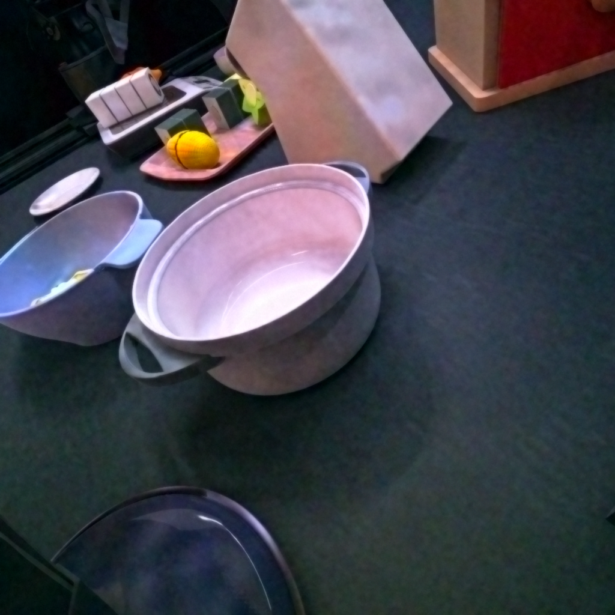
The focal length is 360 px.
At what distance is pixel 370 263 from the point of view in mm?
159

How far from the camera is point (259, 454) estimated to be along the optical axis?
0.158 meters

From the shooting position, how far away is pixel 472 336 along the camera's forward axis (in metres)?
0.161

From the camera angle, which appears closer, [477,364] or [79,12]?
[477,364]

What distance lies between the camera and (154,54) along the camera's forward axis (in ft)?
2.626

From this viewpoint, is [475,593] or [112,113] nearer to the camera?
[475,593]

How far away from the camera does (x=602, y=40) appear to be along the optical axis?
24.7cm

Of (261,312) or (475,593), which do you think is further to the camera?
(261,312)

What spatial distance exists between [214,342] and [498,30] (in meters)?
0.293

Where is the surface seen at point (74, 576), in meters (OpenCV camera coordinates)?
(-0.062, 0.071, 0.094)

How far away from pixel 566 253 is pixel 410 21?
0.472m

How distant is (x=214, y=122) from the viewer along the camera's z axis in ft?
1.534

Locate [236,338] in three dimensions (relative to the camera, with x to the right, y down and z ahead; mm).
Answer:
(-25, 11, 125)

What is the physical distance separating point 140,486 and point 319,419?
9.1cm

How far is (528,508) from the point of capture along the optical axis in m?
0.116

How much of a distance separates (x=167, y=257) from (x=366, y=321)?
0.361 feet

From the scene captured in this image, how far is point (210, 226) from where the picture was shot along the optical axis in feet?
0.676
